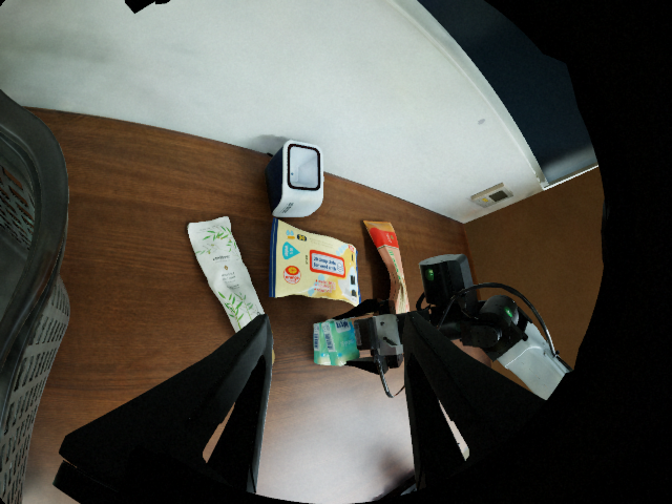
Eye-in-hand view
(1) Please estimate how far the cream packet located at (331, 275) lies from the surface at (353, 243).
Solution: 143 mm
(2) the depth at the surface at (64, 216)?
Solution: The depth is 87 mm.
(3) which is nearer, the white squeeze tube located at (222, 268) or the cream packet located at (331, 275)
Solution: Should be the white squeeze tube.
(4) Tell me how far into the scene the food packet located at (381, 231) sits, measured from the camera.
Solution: 653 mm, roughly.
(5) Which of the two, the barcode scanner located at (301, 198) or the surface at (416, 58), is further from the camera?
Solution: The farther one is the barcode scanner located at (301, 198).
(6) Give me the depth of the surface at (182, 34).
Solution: Close to 248 mm.
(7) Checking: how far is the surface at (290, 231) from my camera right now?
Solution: Roughly 479 mm from the viewpoint.
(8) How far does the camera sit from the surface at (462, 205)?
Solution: Approximately 910 mm.
